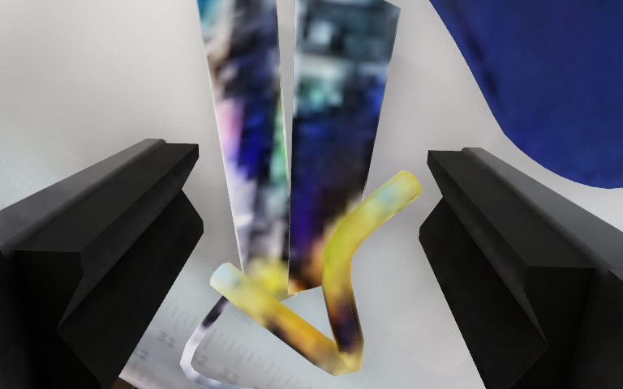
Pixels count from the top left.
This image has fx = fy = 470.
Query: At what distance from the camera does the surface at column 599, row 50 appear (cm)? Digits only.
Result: 11.0
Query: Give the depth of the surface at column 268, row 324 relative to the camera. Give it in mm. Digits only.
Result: 103
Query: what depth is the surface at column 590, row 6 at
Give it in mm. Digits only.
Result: 110
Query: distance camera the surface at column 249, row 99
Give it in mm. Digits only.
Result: 107
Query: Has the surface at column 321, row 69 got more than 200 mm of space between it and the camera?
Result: No.
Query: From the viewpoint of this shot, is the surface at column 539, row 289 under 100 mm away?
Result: Yes.
